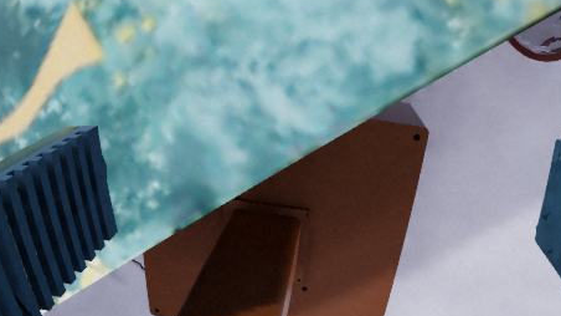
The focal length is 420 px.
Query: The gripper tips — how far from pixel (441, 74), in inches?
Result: roughly 4.1 in
